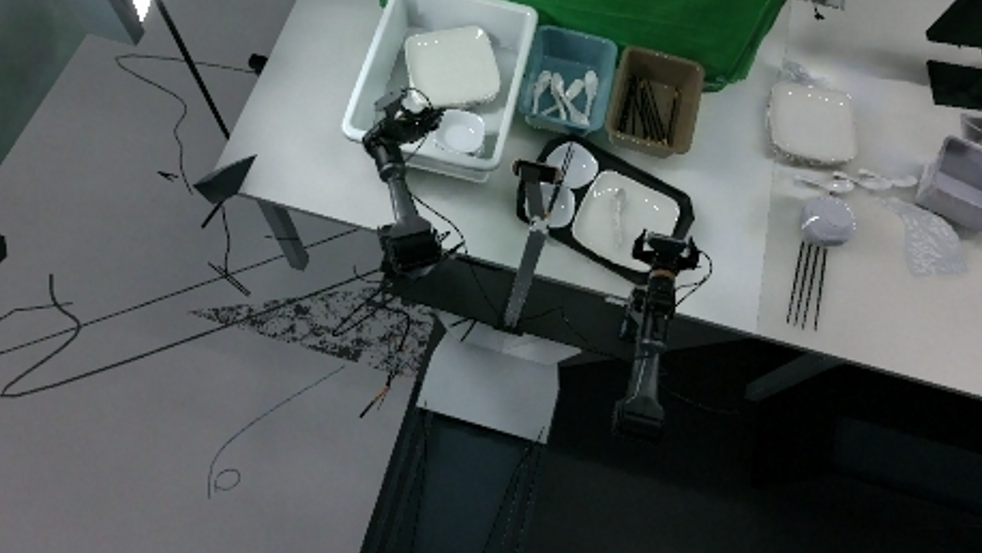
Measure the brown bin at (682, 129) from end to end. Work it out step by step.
True size ≈ 22.8 cm
Opposite edges: (613, 93), (696, 114)
Size in the image = √((696 - 613)² + (114 - 93)²) = 86 px
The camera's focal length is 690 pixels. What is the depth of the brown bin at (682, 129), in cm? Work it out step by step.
Distance = focal length · true size / size in the image = 690 · 22.8 / 86 = 182.9 cm
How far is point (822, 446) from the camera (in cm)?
187.1
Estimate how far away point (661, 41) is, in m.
1.905
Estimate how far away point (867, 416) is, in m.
1.843
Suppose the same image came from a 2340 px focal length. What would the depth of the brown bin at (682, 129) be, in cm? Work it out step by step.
Distance = focal length · true size / size in the image = 2340 · 22.8 / 86 = 620.4 cm
